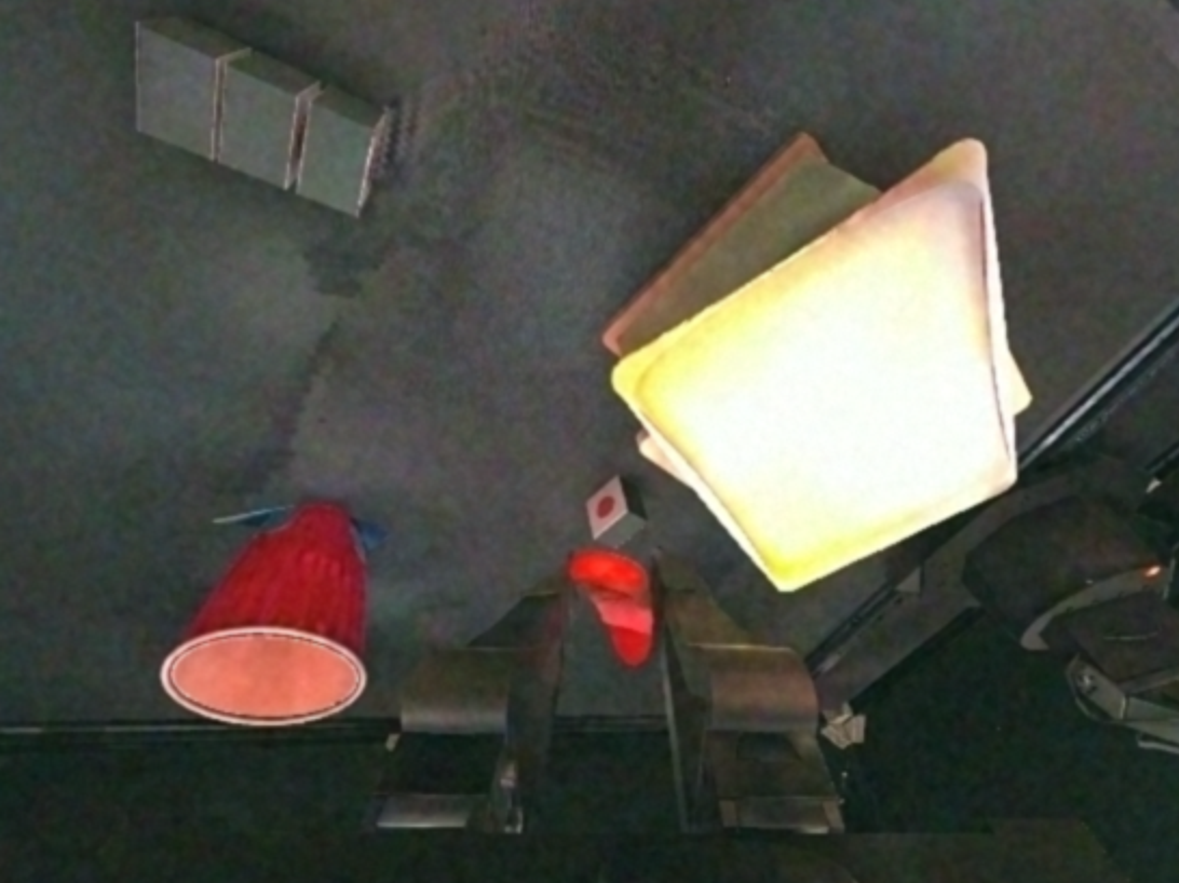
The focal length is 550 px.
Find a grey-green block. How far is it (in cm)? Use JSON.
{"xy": [191, 113], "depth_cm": 19.5}
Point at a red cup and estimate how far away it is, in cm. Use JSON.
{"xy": [275, 620], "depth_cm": 28.6}
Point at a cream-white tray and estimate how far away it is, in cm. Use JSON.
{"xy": [828, 445], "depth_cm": 26.4}
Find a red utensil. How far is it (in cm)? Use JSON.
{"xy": [629, 590], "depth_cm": 13.9}
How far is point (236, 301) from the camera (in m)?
0.275
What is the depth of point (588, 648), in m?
0.561
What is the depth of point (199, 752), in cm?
51.4
